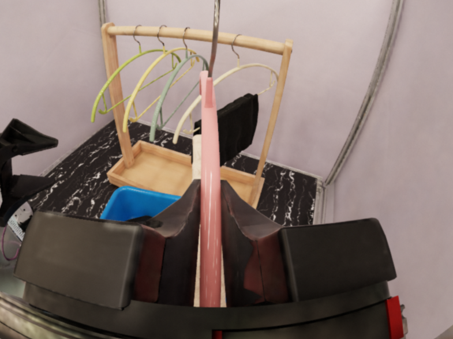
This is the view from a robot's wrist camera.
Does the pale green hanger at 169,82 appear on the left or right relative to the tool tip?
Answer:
left
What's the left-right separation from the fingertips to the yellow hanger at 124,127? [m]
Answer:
0.207 m left
